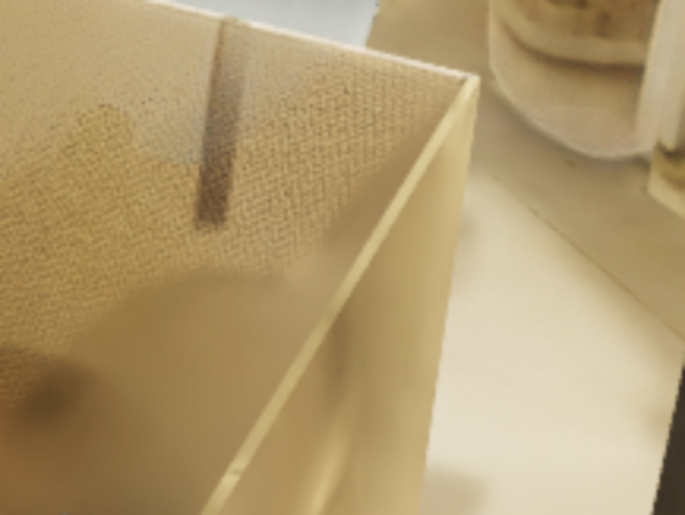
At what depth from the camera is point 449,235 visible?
27.49 inches

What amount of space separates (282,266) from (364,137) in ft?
0.211

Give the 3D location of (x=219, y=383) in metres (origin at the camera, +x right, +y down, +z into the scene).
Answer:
(-0.046, 0.047, 0.773)

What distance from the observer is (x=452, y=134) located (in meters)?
0.660

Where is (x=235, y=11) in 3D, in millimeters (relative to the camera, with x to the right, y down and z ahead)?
(-42, -96, 794)

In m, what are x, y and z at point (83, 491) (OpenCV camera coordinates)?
(-0.103, 0.093, 0.820)

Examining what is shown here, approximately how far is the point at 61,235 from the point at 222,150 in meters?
0.079

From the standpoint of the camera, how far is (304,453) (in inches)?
22.62

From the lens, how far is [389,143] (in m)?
0.700

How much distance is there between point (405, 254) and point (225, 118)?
11.0cm

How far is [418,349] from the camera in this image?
0.695m

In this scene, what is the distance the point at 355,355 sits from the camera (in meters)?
0.605

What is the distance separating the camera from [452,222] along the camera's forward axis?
0.698 meters

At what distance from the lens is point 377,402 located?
0.652 meters

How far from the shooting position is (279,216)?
728mm
